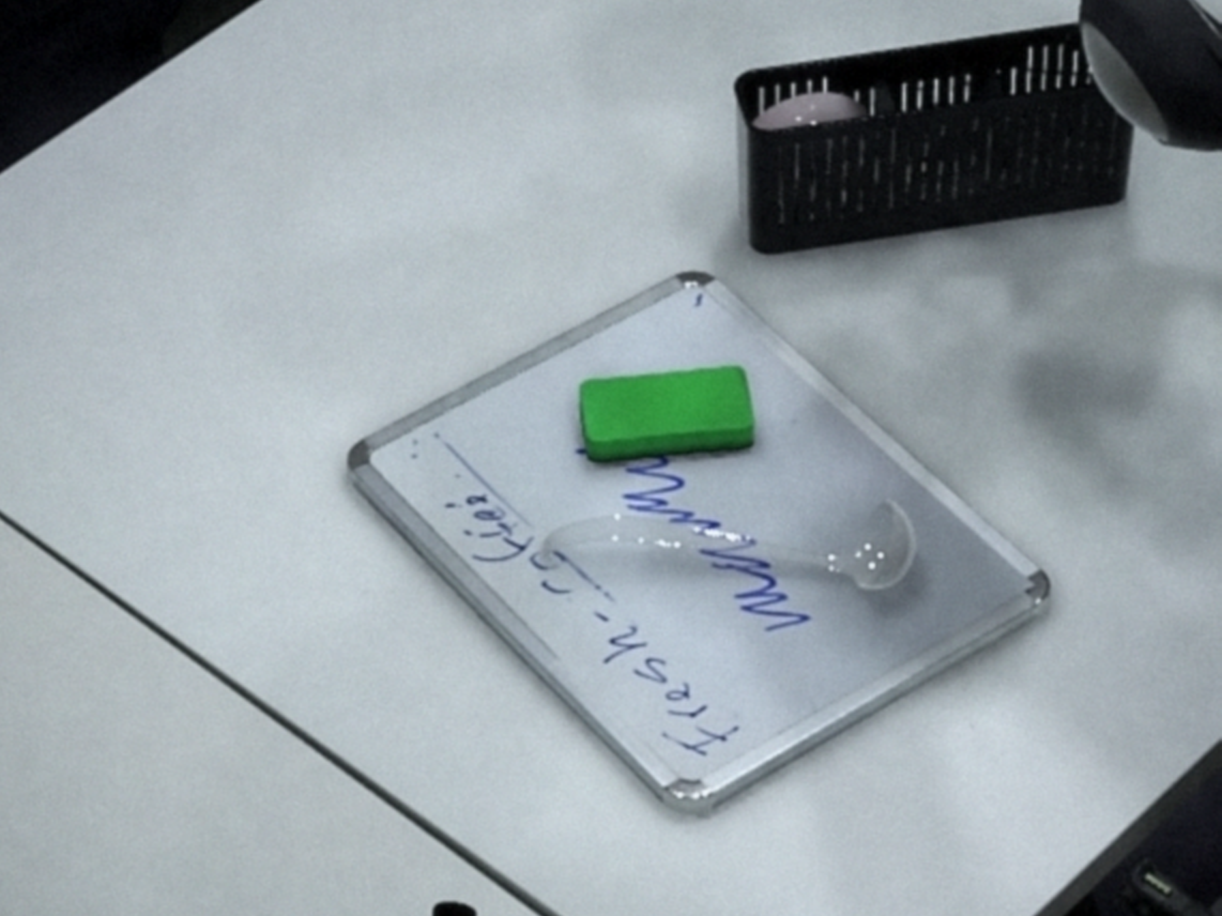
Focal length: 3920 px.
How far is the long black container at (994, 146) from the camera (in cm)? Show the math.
Physical span ≈ 12.4 cm
Opposite edges: (919, 45), (945, 228)
Apparent span = sqrt((945 - 919)^2 + (228 - 45)^2) = 185 px
Depth = focal length * physical span / apparent span = 3920 * 12.4 / 185 = 262.7 cm
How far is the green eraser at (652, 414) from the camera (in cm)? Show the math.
Physical span ≈ 10.5 cm
Opposite edges: (582, 421), (751, 406)
Apparent span = sqrt((751 - 582)^2 + (421 - 406)^2) = 170 px
Depth = focal length * physical span / apparent span = 3920 * 10.5 / 170 = 242.1 cm
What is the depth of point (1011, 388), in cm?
247.4
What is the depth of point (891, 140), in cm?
250.7
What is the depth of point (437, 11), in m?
2.75
